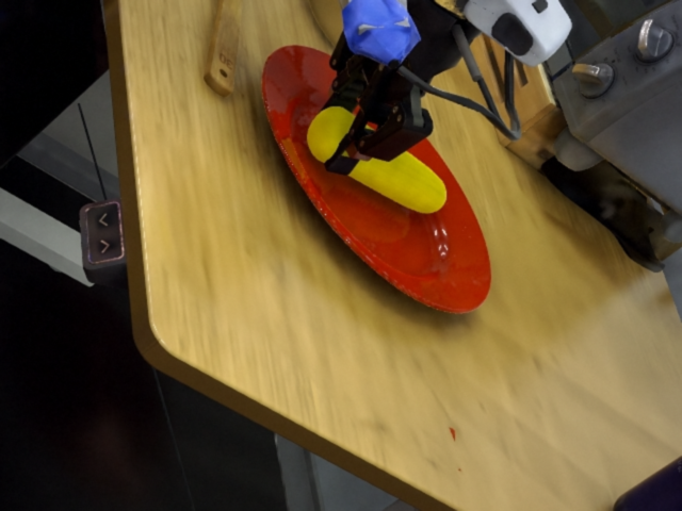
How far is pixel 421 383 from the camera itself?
1376 millimetres

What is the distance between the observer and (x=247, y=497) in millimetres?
2699

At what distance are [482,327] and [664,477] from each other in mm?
187

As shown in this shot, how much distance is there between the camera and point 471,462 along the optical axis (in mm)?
1361

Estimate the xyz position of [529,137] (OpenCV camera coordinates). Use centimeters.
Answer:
(17.9, -11.2, 179.3)

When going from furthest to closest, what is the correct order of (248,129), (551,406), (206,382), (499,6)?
(551,406)
(248,129)
(499,6)
(206,382)

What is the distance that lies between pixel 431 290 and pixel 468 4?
0.24 metres

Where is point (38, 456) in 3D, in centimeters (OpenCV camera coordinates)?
(-38.4, 25.5, 239.0)

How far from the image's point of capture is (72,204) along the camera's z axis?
2.81 meters

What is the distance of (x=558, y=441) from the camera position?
58.90 inches

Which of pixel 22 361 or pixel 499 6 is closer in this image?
pixel 499 6

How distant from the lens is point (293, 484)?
2.20 meters

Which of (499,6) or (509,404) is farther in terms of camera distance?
(509,404)

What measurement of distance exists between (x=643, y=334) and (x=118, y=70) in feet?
2.18

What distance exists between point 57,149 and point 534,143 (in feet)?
3.44

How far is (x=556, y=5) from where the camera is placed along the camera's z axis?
1.35 m

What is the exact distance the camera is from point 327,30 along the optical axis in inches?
63.84
